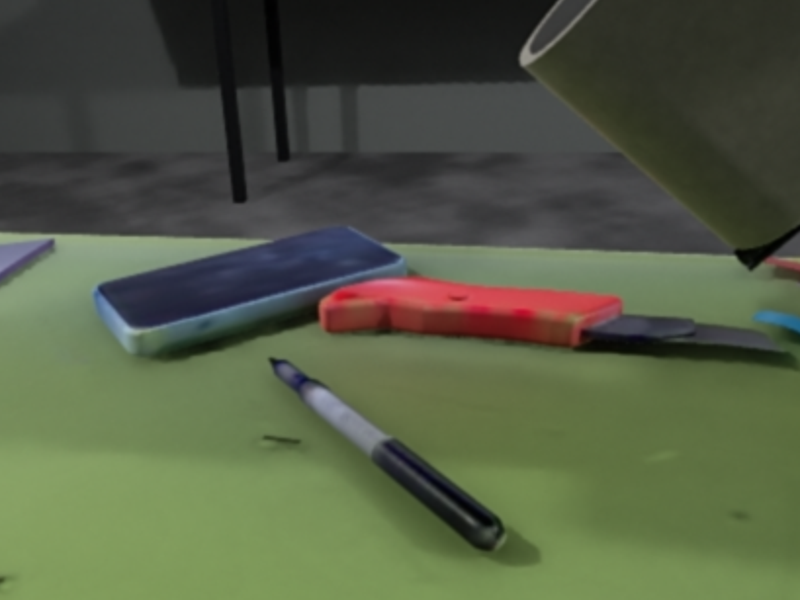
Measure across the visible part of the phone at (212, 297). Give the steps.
True size ≈ 15.4 cm
Edge pixels: (108, 324), (396, 252)
Apparent size = sqrt((396 - 108)^2 + (324 - 252)^2) = 297 px
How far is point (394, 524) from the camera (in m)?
0.308
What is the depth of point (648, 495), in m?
0.311
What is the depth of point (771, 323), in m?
0.412
